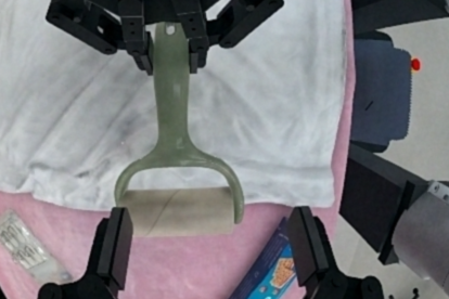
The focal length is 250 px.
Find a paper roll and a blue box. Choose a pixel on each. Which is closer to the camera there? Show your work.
Paper roll: at (182, 220), depth ~ 20.5 cm
Blue box: at (280, 267), depth ~ 31.7 cm
Compare the depths: 20.5 < 31.7
Closer to the camera: paper roll
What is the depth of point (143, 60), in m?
0.171
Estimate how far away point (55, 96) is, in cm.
28.2
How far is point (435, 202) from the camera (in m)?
0.286
